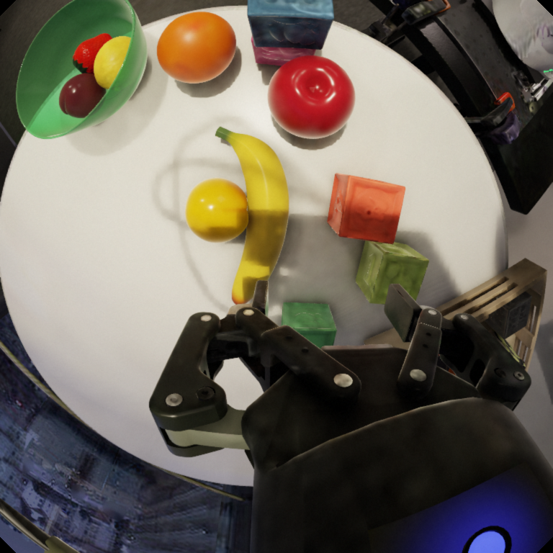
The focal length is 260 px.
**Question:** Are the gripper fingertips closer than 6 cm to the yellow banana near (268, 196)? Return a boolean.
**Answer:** false

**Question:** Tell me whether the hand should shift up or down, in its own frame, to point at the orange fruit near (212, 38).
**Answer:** up

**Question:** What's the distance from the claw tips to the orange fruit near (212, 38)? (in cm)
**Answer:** approximately 21.3 cm

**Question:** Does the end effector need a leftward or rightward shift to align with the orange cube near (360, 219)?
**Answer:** right

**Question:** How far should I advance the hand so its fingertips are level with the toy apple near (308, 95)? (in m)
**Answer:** approximately 0.039 m

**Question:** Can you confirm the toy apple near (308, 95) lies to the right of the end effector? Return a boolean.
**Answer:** false

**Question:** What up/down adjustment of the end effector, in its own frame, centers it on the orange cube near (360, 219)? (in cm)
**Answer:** 3.6 cm up

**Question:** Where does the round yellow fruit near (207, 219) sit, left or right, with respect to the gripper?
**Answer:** left

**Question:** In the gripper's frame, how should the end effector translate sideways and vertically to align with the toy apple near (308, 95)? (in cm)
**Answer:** 1.1 cm left; 13.3 cm up

